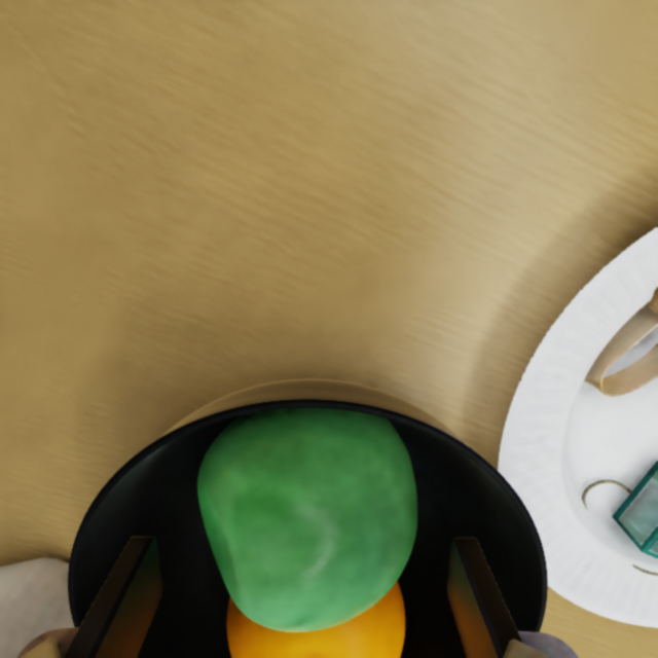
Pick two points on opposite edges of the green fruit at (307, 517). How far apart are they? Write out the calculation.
Actual size ≈ 7.2 cm
Edges: (206, 532), (417, 502)
Apparent size = √((417 − 206)² + (532 − 502)²) = 213 px
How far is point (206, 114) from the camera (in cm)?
17.6
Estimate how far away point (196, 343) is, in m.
0.20
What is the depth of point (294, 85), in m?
0.17
